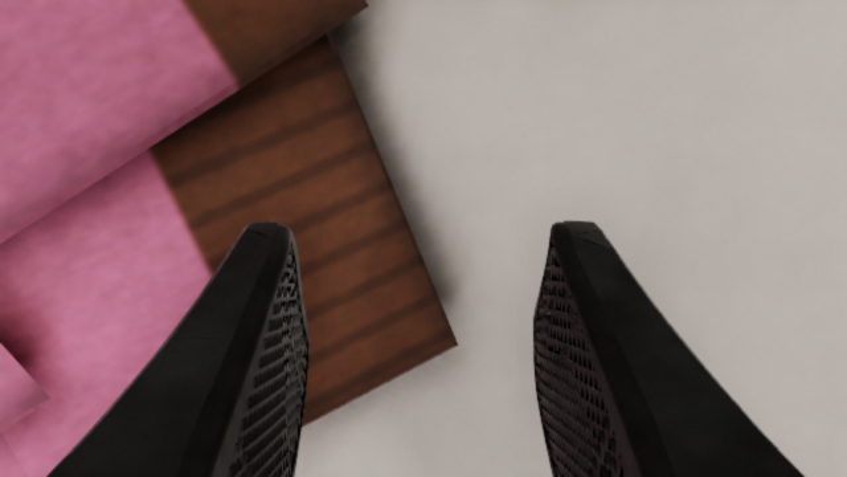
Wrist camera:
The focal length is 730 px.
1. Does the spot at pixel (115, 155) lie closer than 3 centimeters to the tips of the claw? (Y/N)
N
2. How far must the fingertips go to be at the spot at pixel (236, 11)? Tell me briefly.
4.6 centimeters from the fingertips.
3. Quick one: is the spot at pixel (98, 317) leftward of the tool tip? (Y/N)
Y
